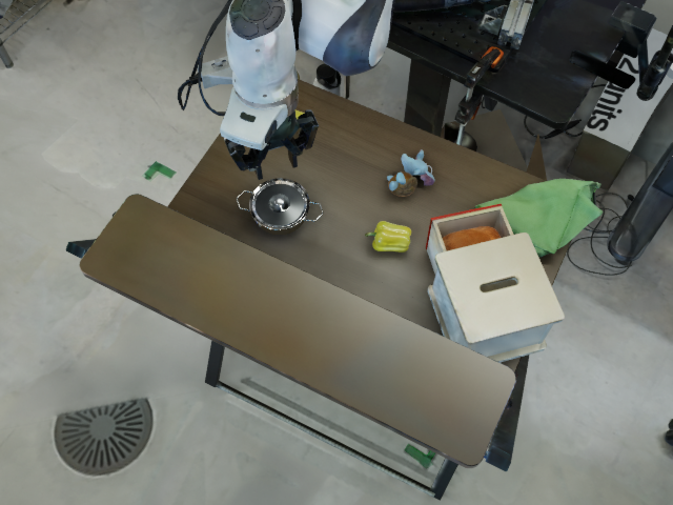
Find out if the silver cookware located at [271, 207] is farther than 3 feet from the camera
Yep.

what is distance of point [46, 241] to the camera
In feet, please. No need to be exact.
7

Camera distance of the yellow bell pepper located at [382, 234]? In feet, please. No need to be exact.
4

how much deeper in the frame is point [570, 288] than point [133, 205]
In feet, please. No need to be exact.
3

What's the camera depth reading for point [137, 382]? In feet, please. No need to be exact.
6

